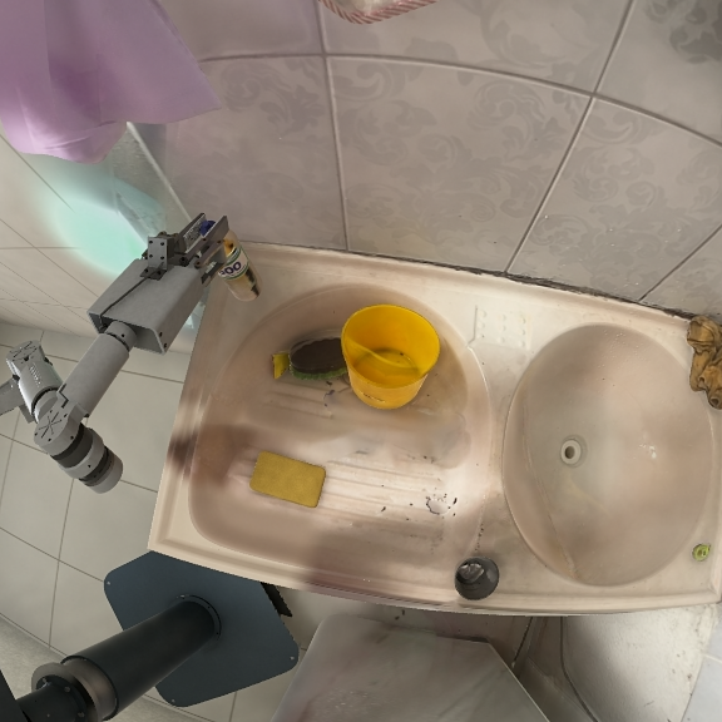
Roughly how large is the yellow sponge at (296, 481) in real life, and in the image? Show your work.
Real span ≈ 11.6 cm
Opposite edges: (254, 469), (322, 489)
Span in the image = √((322 − 254)² + (489 − 469)²) = 71 px
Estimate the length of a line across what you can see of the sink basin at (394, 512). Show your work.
Real span ≈ 47.6 cm
Opposite edges: (206, 400), (494, 458)
Span in the image = √((494 − 206)² + (458 − 400)²) = 294 px
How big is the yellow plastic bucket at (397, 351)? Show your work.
Real span ≈ 17.7 cm
Opposite edges: (390, 304), (390, 408)
Span in the image = 408 − 304 = 104 px
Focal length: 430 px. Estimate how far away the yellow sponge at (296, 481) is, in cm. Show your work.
Depth = focal length × real span ÷ span in the image = 430 × 11.6 ÷ 71 = 70.3 cm
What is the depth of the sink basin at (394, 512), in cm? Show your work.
Depth = focal length × real span ÷ span in the image = 430 × 47.6 ÷ 294 = 69.6 cm
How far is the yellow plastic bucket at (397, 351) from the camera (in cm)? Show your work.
Depth = focal length × real span ÷ span in the image = 430 × 17.7 ÷ 104 = 73.2 cm
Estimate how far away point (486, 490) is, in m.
0.58
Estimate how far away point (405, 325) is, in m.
0.74
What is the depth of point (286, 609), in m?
1.21
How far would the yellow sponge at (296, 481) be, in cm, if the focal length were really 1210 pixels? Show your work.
Depth = focal length × real span ÷ span in the image = 1210 × 11.6 ÷ 71 = 197.7 cm
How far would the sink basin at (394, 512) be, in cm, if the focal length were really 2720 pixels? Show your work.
Depth = focal length × real span ÷ span in the image = 2720 × 47.6 ÷ 294 = 440.4 cm
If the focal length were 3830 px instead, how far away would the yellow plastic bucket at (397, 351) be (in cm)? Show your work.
Depth = focal length × real span ÷ span in the image = 3830 × 17.7 ÷ 104 = 651.8 cm
